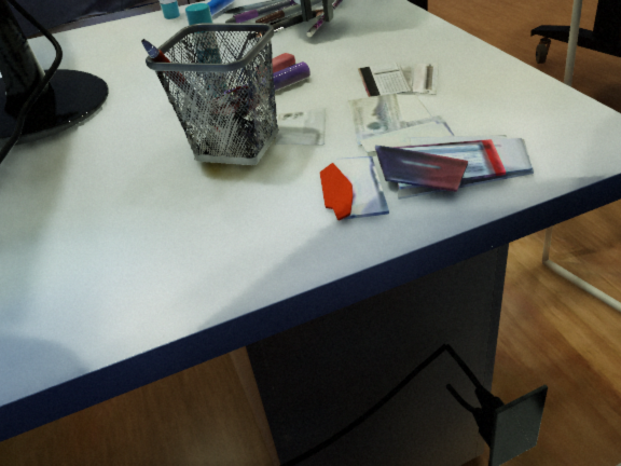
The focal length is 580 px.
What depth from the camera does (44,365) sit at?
1.347ft

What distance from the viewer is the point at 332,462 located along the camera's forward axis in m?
0.874

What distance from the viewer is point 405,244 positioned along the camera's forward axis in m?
0.459

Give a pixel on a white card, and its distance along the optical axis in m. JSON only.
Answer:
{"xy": [359, 175], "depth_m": 0.536}

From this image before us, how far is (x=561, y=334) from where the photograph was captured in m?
1.268

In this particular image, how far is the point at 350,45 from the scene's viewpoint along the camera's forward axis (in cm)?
79.1

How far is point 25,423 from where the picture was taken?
40.4 cm

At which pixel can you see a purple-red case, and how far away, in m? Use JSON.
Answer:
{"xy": [442, 175], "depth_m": 0.504}

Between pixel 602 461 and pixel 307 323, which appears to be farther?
pixel 602 461

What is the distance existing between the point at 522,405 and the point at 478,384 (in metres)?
0.071

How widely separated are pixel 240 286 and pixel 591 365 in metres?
1.019

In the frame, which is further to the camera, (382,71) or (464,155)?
(382,71)

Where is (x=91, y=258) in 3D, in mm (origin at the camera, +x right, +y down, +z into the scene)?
(-181, 21, 497)

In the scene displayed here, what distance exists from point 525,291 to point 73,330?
1177 millimetres

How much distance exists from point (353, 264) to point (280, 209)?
0.101m

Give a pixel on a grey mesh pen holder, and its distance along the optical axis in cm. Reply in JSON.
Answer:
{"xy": [260, 147], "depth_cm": 57.8}

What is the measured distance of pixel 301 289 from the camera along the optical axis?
0.434 meters

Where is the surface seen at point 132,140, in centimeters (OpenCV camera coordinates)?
(-19.4, -10.0, 65.1)

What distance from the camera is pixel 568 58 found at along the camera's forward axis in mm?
1117

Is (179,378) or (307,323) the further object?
(179,378)

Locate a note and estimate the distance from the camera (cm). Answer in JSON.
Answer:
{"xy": [374, 119], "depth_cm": 61.8}
